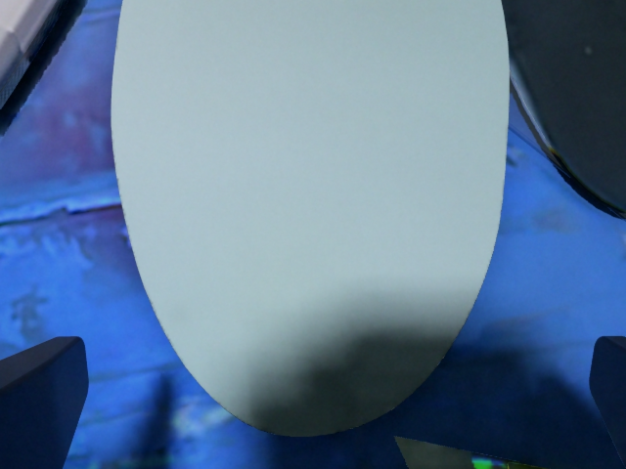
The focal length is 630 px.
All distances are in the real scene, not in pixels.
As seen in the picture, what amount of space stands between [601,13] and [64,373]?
15.1cm

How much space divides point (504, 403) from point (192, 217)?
0.088 m

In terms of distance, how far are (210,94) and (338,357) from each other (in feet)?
0.214

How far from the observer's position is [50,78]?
162 millimetres

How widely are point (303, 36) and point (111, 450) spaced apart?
108 mm

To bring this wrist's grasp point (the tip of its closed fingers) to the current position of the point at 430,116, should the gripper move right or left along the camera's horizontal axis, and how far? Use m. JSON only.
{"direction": "right", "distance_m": 0.022}

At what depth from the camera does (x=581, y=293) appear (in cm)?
15.9

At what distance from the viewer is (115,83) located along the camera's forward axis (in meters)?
0.143

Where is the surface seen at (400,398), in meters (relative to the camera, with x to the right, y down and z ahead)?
(0.019, 0.035, 0.137)

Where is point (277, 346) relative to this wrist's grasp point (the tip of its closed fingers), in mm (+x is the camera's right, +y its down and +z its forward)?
(-13, 2, 29)

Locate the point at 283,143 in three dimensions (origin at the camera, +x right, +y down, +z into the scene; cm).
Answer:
(-0.7, -2.0, 14.2)

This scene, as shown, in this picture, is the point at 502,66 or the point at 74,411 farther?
the point at 502,66

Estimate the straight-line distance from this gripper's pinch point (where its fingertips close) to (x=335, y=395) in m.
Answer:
0.031

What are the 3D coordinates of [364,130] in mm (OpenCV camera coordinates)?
(12, -23, 142)

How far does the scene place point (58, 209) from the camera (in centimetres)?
15.8

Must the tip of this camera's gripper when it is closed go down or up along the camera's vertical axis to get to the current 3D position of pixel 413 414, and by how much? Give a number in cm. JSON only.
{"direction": "down", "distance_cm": 2.1}

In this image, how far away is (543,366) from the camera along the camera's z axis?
0.513 ft

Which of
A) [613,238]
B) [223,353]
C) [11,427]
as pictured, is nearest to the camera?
[11,427]

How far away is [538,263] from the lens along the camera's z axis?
15.9 cm

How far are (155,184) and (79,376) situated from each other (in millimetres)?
51

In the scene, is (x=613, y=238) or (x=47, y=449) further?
(x=613, y=238)

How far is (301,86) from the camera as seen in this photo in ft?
0.470

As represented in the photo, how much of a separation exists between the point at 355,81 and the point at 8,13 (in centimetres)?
8.6

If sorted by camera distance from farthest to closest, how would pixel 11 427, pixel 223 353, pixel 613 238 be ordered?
pixel 613 238 → pixel 223 353 → pixel 11 427

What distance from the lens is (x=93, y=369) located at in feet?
0.505

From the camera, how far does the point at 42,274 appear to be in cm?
15.6

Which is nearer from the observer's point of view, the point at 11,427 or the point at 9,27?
the point at 11,427
